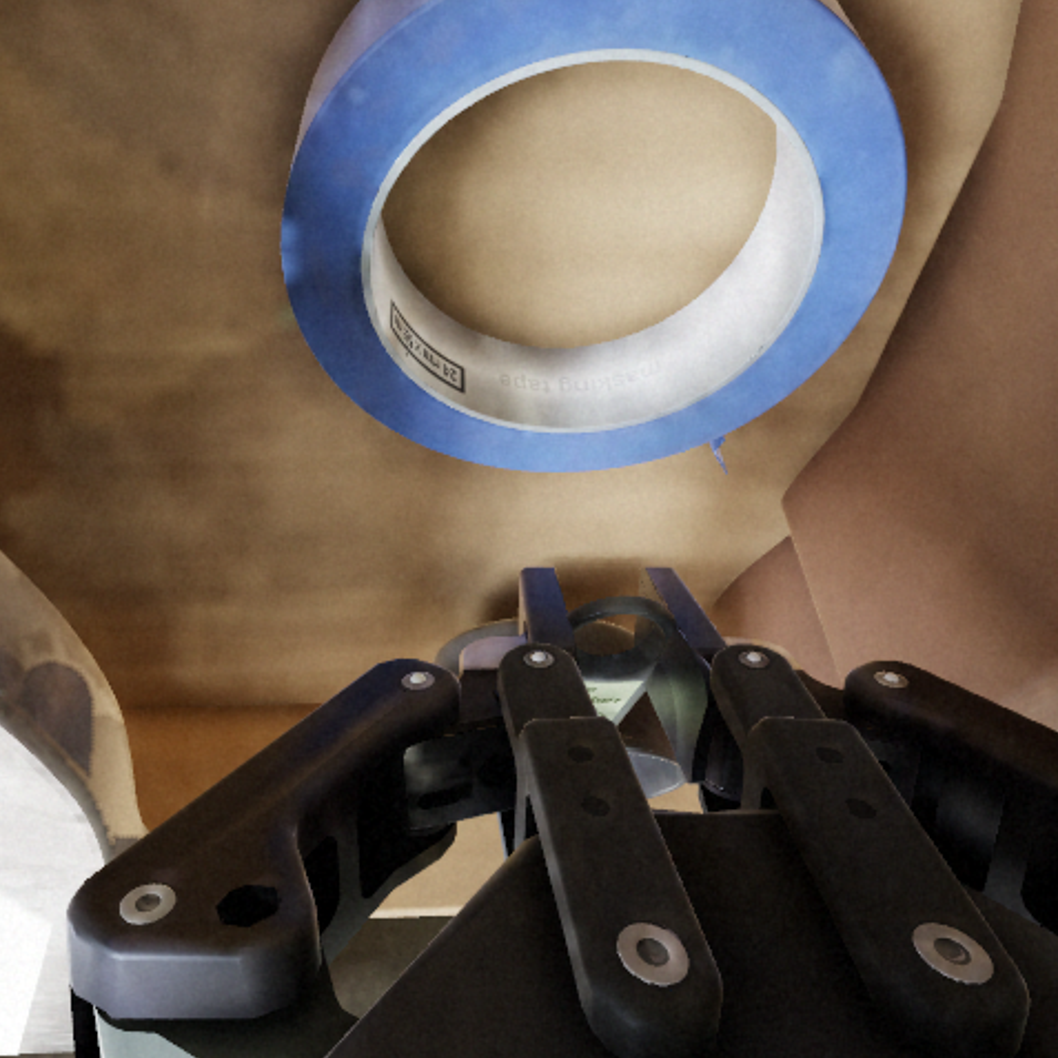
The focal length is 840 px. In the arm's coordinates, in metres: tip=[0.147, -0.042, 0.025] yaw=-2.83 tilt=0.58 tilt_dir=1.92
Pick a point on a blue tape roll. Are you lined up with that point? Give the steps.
Blue tape roll: at (500, 395)
Spot straight below the gripper: (564, 406)
Offset right in the image ≈ -0.019 m
Offset up in the image ≈ 0.022 m
Image right, in the arm's axes = (cos(yaw), sin(yaw)) = (cos(-2.83), sin(-2.83)) = (-0.952, -0.307)
Image up, in the arm's axes = (-sin(yaw), cos(yaw)) = (0.307, -0.952)
Move = offset right * image right + offset up * image up = -0.019 * (-0.952, -0.307) + 0.022 * (0.307, -0.952) = (0.025, -0.015) m
New position = tip + move = (0.147, -0.042) + (0.025, -0.015) = (0.172, -0.057) m
Length of the move = sqrt(0.025^2 + (-0.015)^2) = 0.029 m
Lined up (within 0.02 m)? 0.029 >= 0.02, so no
